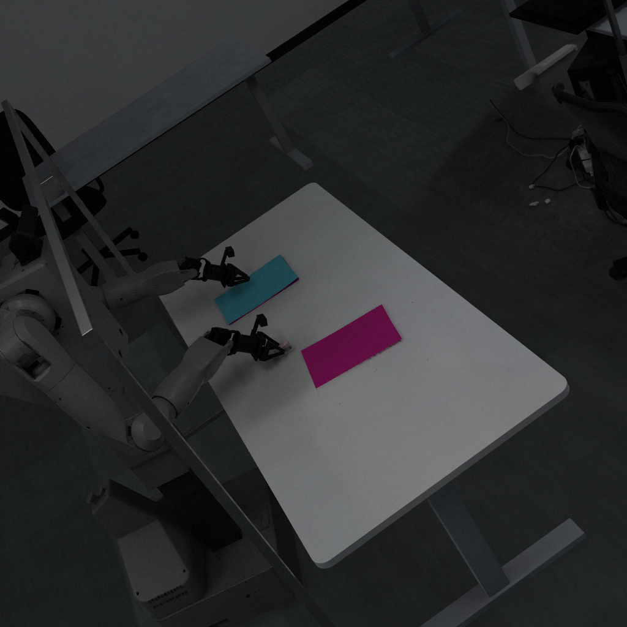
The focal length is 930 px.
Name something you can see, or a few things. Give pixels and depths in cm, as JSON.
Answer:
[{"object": "magenta paper sheet", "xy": [327, 351], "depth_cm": 294.8}, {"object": "light blue paper sheet", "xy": [229, 303], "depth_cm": 344.2}]

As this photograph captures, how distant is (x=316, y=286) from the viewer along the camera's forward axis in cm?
326.1

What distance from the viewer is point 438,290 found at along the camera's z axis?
2920 mm

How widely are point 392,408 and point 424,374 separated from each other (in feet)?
0.461

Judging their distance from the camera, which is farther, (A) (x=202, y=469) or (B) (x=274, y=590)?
(B) (x=274, y=590)

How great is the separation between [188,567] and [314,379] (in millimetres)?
803

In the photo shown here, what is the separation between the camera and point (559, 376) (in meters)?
2.407

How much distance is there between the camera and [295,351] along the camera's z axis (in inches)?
119.32

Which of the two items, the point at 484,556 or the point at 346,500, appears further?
the point at 484,556

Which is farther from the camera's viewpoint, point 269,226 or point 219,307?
point 269,226

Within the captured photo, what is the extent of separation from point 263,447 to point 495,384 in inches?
28.16

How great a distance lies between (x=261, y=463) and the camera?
2.692 metres

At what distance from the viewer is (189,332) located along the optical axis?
3.427 meters

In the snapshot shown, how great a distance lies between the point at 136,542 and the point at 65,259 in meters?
1.450

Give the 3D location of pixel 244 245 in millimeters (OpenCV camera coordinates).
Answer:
(-278, -273, 3729)

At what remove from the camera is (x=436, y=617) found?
9.522ft

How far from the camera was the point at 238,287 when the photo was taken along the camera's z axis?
11.466 feet

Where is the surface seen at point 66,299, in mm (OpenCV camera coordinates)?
(-694, -40, 2599)
